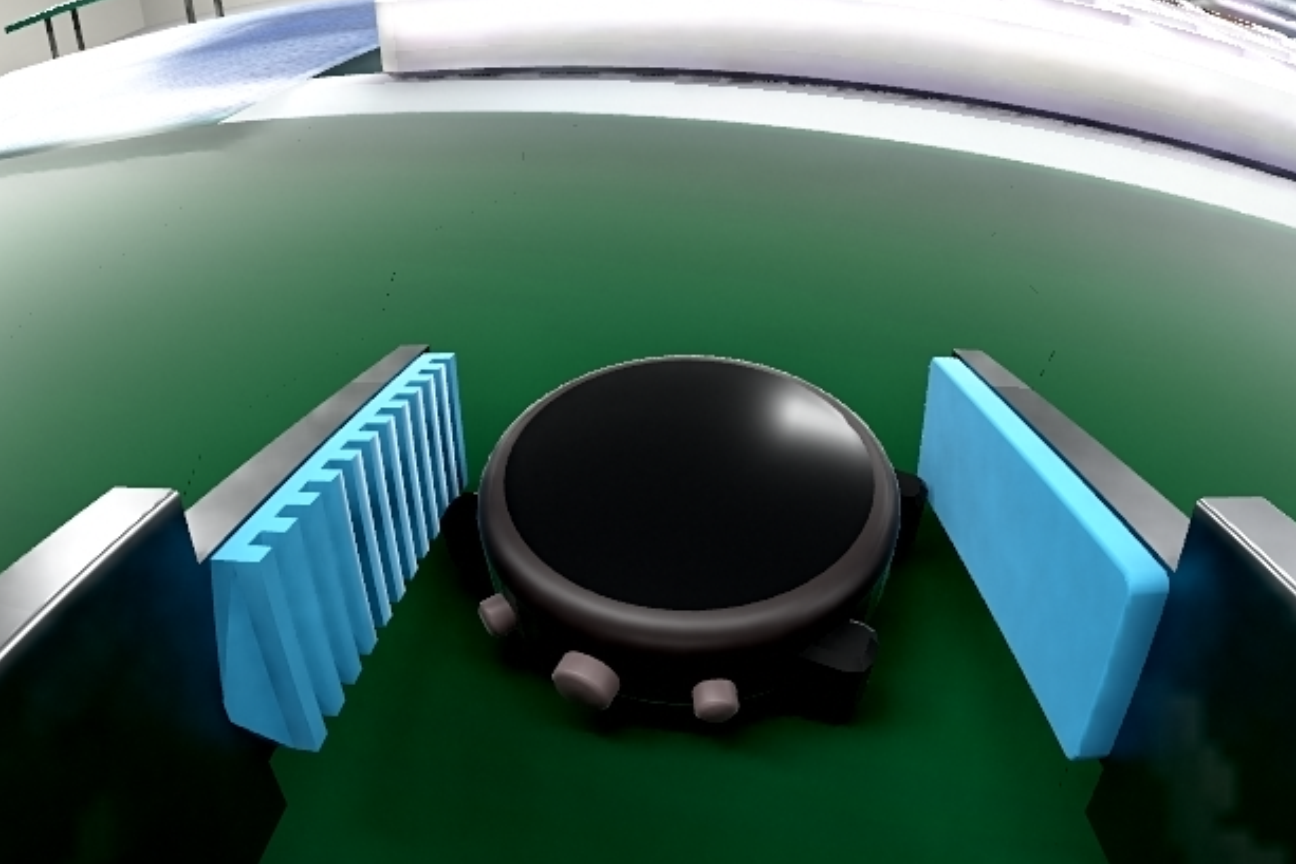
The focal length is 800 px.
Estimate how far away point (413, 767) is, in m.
0.072
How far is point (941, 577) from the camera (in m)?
0.092
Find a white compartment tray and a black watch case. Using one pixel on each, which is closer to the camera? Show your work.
White compartment tray: at (1227, 87), depth ≈ 19.9 cm
Black watch case: at (656, 558), depth ≈ 7.2 cm
Comparison: 7.2 < 19.9
Answer: black watch case
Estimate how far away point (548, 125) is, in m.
0.219
